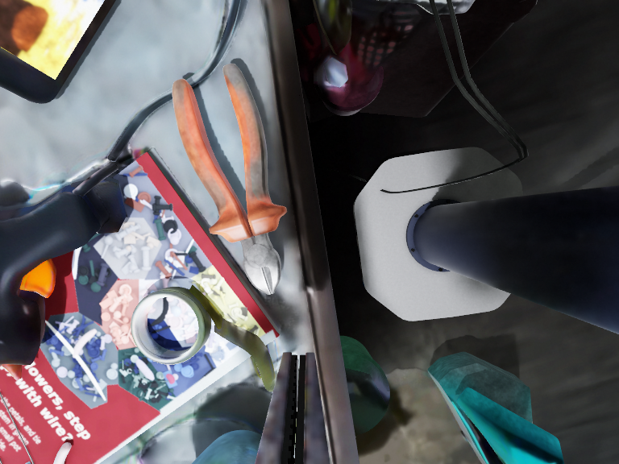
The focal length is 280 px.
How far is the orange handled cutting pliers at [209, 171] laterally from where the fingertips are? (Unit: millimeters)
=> left by 61
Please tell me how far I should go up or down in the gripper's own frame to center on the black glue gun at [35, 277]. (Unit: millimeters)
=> up by 35
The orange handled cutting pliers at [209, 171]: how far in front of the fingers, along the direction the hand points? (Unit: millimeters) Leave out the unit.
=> 65
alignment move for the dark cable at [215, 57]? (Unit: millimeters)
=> left by 58, up by 177
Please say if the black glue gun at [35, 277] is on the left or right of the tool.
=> left
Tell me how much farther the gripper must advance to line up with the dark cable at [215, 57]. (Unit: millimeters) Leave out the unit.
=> 89
